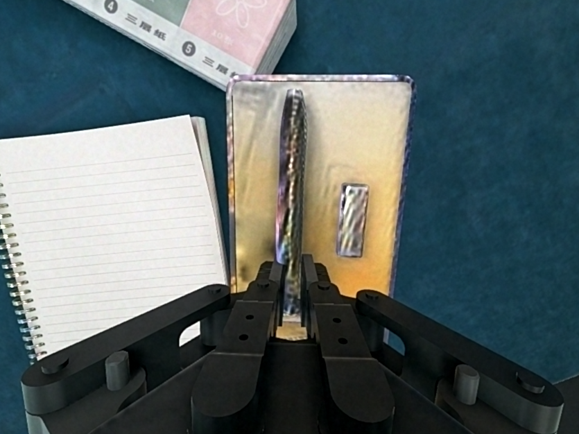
What is the range offset of the white spiral notebook @ x=95, y=251 behind the surface at x=404, y=124? Answer in inches. Answer in a sentence. -> Relative to the camera, the white spiral notebook @ x=95, y=251 is deeper than the surface at x=404, y=124 by 3.7 inches.
So how far away from us is the surface at x=392, y=345 in this picture? Answer in inches. Answer in a sentence. -> The distance between the lens and the surface at x=392, y=345 is 9.7 inches.
Hey, which is nearer the camera, the surface at x=403, y=170 or the surface at x=44, y=102? Answer in a sentence. -> In the depth comparison of the surface at x=403, y=170 and the surface at x=44, y=102, the closer one is the surface at x=403, y=170.
Estimate, in the real 3D scene, the distance from the surface at x=392, y=345 to the white spiral notebook @ x=95, y=251. Answer in inches. Answer in a sentence. -> The vector from the surface at x=392, y=345 to the white spiral notebook @ x=95, y=251 has a length of 10.6 inches.
Identify whichever of the surface at x=88, y=245 and the surface at x=437, y=22 lies farther from the camera. Answer in a sentence. -> Between the surface at x=88, y=245 and the surface at x=437, y=22, the one lying at greater depth is the surface at x=88, y=245.
What's the distance to the surface at x=19, y=19 from the camera position? Answer in inches. Answer in a sentence. -> From where the picture was taken, the surface at x=19, y=19 is about 8.0 inches away.
Give an estimate of the distance between the surface at x=88, y=245 and the surface at x=19, y=19. Answer in inches. Answer in a sentence. -> From the surface at x=88, y=245 to the surface at x=19, y=19 it is 7.2 inches.
How far apart are the surface at x=404, y=124 and the surface at x=44, y=102 in real space, point to point? Answer in inches. Answer in a sentence. -> The surface at x=404, y=124 and the surface at x=44, y=102 sit about 10.8 inches from each other.
